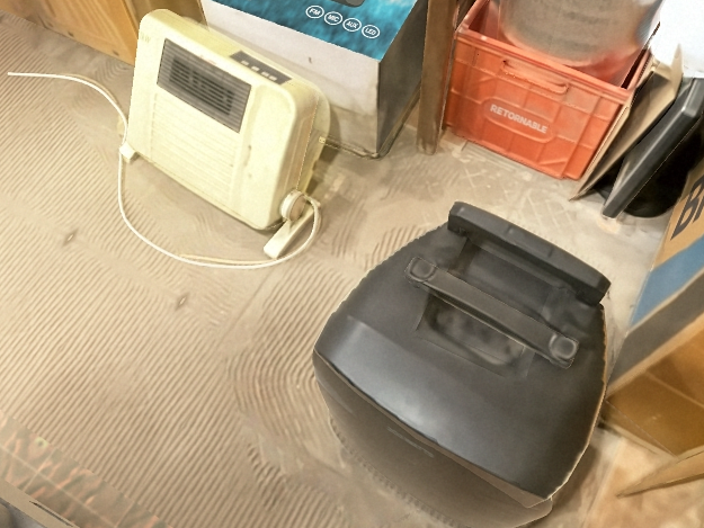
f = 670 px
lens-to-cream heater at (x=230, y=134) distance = 132 cm
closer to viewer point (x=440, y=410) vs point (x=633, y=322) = Point (x=440, y=410)
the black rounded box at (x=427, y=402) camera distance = 74 cm
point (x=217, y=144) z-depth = 134 cm
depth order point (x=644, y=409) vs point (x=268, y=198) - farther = Point (x=268, y=198)
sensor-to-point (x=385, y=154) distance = 146 cm
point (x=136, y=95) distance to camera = 141 cm
